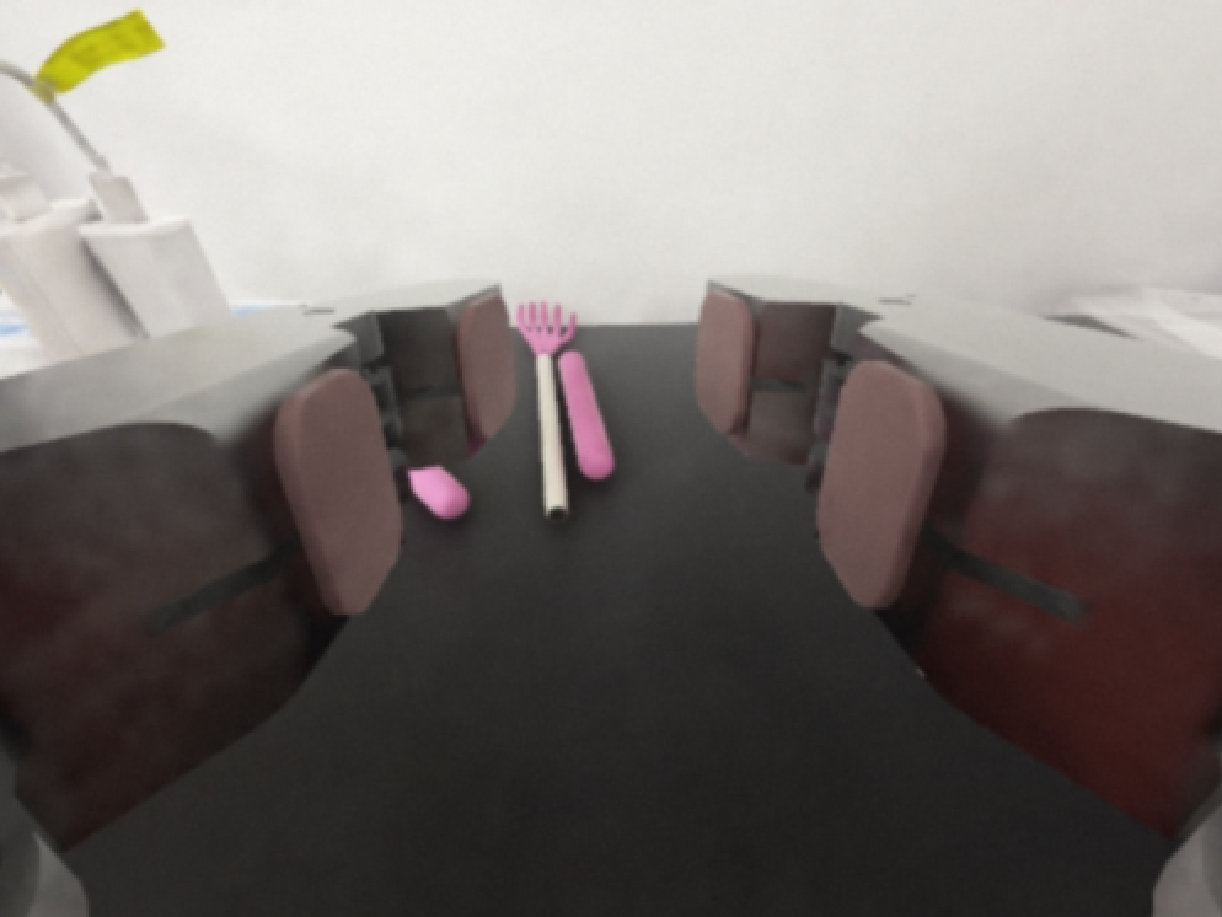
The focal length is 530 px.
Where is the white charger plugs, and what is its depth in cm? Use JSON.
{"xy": [180, 281], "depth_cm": 23.6}
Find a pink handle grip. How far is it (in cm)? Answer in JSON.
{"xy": [574, 379], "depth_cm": 25.7}
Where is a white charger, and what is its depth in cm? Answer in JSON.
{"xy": [50, 269], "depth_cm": 22.0}
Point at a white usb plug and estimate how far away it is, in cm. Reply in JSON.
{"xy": [25, 202], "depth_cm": 21.5}
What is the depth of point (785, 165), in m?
0.324
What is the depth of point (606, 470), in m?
0.207
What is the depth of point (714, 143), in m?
0.320
